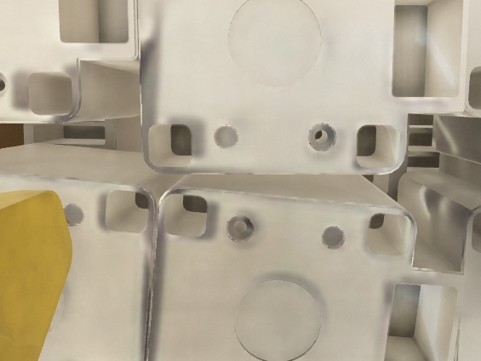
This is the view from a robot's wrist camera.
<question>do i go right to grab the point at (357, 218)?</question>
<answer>Yes.</answer>
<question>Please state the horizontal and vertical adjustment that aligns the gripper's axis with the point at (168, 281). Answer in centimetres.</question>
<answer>2.6 centimetres left / 3.2 centimetres down.</answer>
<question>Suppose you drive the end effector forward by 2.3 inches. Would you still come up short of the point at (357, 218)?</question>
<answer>No.</answer>
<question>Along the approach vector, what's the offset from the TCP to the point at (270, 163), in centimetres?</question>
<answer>3.0 centimetres.</answer>
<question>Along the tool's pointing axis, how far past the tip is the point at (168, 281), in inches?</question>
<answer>0.8 inches.</answer>
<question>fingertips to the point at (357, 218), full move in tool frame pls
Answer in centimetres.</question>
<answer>1.9 centimetres right / 1.8 centimetres down / 2.5 centimetres forward.</answer>
